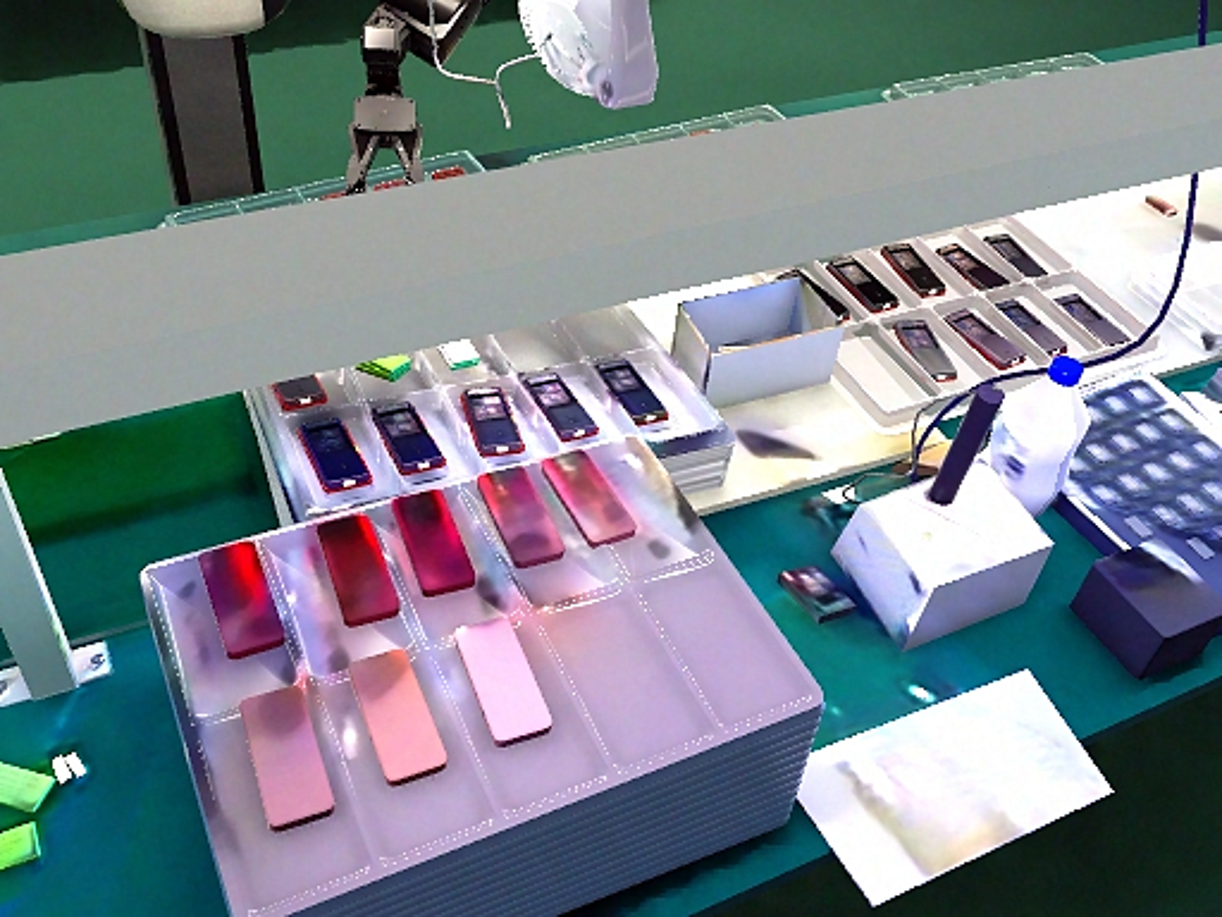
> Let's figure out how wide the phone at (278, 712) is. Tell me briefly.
1.9 in, roughly.
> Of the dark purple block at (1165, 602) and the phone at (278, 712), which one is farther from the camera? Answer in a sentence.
The farther one is the dark purple block.
